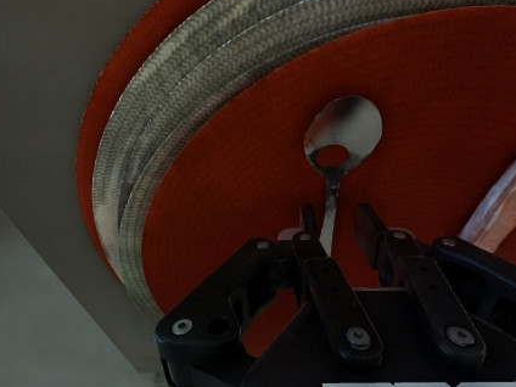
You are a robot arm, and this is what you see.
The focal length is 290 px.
[INFO] fingertips to the point at (95, 264): 180mm left, 64mm down, 44mm forward
[INFO] the point at (436, 234) offset from the fingertips along pointing direction: 22mm
[INFO] wrist-cam fingertip alignment to the point at (436, 234): 77mm right, 24mm down
